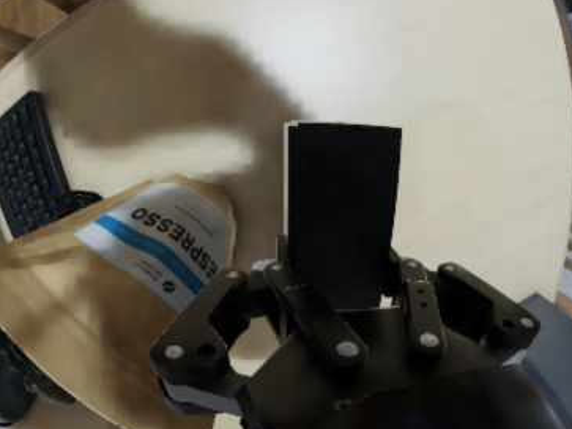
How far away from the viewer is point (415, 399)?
0.04 meters

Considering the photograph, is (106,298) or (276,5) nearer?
(106,298)

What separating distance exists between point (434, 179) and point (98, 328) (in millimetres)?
332

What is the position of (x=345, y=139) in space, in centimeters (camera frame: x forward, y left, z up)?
(11.9, -2.6, 3.2)

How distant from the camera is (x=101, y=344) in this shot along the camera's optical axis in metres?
0.12

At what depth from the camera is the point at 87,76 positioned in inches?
9.29

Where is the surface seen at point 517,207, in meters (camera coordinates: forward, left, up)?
(0.311, -0.321, 0.012)

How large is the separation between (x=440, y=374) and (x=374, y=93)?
0.855 ft

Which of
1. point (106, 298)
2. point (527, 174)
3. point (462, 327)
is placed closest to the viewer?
point (462, 327)

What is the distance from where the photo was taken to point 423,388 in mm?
37

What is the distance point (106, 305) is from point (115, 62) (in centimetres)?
24.4

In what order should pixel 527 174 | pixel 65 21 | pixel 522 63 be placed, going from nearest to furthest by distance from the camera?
pixel 65 21
pixel 522 63
pixel 527 174

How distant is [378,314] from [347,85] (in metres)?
0.23

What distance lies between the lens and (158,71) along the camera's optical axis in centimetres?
24.4

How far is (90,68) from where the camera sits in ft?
0.77

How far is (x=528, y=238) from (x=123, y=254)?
500 mm

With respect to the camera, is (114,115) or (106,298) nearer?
(106,298)

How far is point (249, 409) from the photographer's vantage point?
60mm

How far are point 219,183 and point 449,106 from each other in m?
0.26

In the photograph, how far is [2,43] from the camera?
0.677ft

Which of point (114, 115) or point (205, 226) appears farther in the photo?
point (114, 115)

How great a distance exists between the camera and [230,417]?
0.42m

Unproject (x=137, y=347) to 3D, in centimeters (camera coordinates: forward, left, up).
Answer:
(13.5, 8.2, -7.4)
